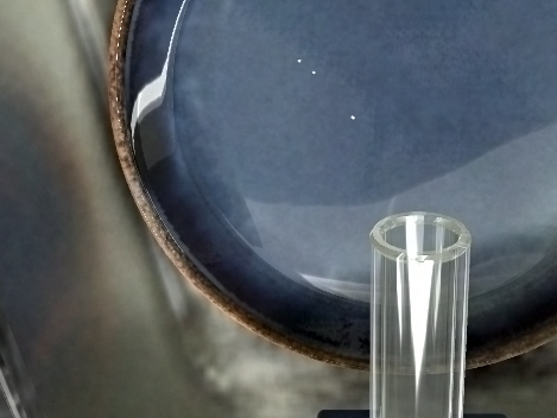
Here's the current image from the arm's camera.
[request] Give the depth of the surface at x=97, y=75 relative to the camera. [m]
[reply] The camera is 0.359 m from the surface at x=97, y=75.
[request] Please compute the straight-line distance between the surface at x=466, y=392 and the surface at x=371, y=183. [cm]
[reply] About 10.1 cm, straight-line.
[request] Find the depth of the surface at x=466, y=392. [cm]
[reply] Maybe 39.1 cm.
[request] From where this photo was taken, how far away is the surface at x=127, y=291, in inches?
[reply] I'd say 14.1 in.
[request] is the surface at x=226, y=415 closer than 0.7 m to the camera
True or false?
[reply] True.
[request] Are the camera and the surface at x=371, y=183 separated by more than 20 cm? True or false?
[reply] True.
